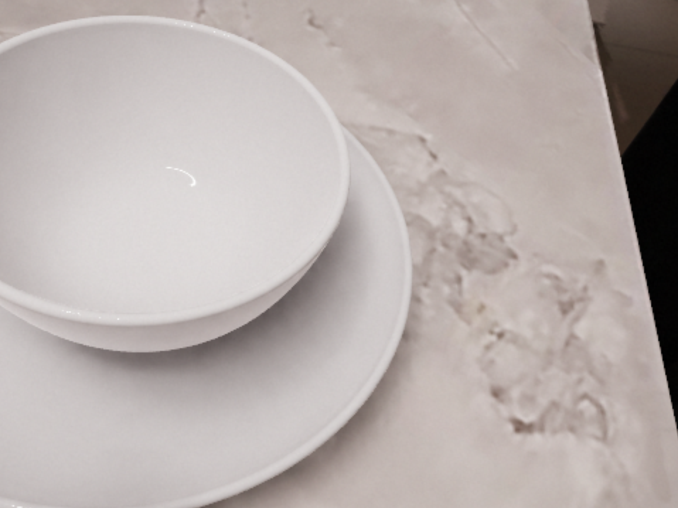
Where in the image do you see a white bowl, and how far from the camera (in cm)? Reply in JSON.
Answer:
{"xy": [171, 132], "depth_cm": 23.7}

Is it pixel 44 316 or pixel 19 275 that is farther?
pixel 19 275

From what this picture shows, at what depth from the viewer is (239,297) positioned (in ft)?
0.523

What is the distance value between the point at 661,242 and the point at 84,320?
0.411 meters

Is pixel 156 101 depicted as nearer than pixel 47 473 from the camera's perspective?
No

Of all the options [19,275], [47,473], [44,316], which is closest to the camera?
[44,316]

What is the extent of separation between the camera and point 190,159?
239 mm

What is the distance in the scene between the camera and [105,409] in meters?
0.194

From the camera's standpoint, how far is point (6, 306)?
0.516 feet

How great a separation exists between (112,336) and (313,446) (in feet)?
0.198

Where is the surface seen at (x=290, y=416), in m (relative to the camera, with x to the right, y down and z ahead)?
(-0.014, 0.047, 0.192)

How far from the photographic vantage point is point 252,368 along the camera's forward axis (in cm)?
20.9

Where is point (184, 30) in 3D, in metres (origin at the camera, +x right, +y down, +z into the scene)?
(-0.050, -0.073, 0.217)

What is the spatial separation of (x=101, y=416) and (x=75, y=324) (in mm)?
51

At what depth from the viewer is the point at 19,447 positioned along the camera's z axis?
0.177 m

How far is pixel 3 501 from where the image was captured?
0.157 meters

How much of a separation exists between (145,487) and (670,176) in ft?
1.291

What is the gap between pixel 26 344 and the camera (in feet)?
0.664
